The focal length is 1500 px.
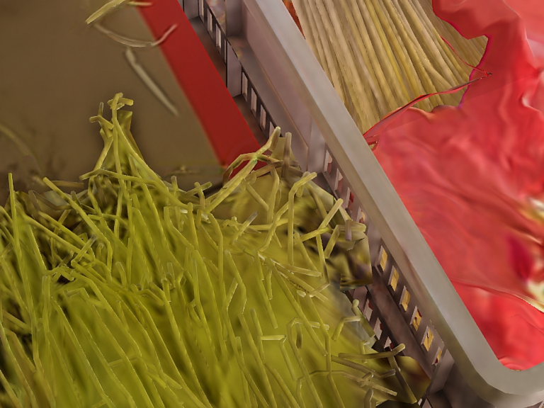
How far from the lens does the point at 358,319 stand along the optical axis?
0.930 m

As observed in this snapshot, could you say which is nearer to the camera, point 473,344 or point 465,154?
point 473,344

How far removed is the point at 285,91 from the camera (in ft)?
3.569

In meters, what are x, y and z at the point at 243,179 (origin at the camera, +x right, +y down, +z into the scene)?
(-0.018, -0.016, 0.967)

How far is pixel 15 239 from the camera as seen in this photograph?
0.950 m

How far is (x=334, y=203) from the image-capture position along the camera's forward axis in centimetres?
97.8

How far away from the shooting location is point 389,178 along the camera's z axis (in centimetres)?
115.6

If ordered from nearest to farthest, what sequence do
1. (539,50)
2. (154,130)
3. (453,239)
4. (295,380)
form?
(295,380)
(154,130)
(453,239)
(539,50)

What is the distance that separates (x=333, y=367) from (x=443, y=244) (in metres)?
0.282

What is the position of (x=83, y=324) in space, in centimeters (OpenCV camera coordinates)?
(-11.2, 7.2, 89.0)

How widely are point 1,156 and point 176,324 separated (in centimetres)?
18.8

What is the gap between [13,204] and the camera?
0.962 metres

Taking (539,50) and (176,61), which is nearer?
(176,61)

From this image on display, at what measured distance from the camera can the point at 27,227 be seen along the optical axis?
95.3 cm

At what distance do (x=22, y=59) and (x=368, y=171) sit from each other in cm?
25.3

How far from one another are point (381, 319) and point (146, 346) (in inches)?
10.24

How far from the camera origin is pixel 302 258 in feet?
3.100

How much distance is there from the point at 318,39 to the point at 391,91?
0.245ft

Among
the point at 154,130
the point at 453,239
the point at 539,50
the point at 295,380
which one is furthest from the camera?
the point at 539,50

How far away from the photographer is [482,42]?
1.309m

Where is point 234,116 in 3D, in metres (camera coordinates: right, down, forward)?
(-0.025, -0.058, 1.003)

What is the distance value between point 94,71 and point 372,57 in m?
0.276
